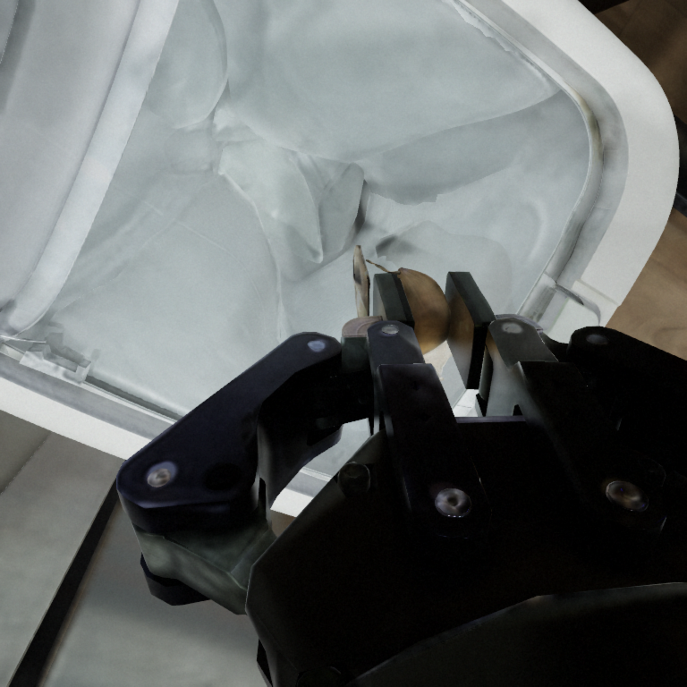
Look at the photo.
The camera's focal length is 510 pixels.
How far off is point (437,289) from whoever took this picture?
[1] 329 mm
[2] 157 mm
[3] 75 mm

2

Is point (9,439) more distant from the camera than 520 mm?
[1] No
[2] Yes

1

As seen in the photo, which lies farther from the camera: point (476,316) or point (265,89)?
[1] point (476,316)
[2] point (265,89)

2

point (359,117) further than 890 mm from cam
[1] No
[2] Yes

1

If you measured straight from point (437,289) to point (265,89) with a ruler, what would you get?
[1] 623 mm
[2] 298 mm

2

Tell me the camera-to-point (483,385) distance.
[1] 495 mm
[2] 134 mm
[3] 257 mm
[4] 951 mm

2

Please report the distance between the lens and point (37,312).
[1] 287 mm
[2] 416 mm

1

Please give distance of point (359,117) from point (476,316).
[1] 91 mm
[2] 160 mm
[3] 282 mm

3

